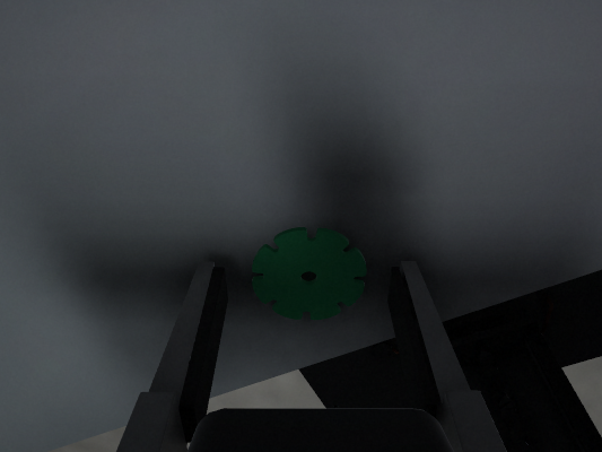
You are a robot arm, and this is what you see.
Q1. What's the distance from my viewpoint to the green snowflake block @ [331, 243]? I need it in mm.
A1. Around 133 mm.

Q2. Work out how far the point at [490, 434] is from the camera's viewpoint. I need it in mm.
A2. Around 84 mm.

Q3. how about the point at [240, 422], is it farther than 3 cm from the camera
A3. Yes.

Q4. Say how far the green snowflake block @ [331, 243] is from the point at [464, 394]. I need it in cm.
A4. Around 5.5 cm.

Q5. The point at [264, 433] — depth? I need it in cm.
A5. Around 4.2 cm.

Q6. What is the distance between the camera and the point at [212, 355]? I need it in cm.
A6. Around 11.4 cm.

